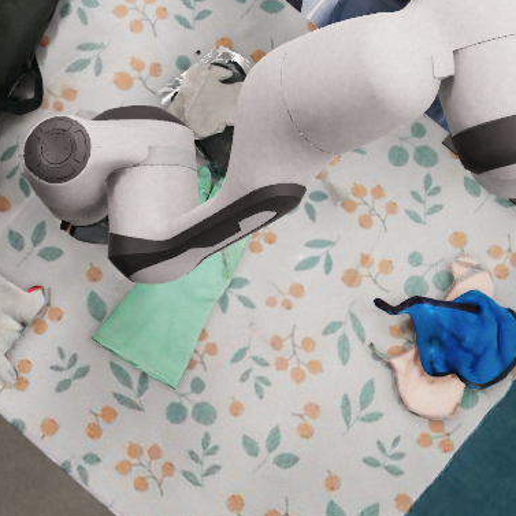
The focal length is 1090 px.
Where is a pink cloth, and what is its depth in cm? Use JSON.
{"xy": [427, 404], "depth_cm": 146.7}
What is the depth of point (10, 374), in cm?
146.6
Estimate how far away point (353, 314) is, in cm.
149.4
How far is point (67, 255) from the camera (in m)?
1.503
